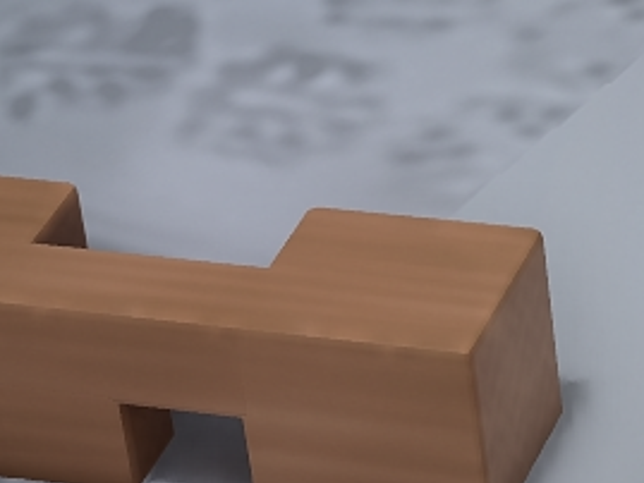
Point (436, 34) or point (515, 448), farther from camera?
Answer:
point (436, 34)
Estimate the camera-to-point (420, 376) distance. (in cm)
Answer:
Close to 33cm.
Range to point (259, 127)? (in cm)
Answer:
It's 39cm away.
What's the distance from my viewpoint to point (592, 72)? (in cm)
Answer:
Estimated at 39cm.
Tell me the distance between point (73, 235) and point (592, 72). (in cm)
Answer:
Roughly 6cm.
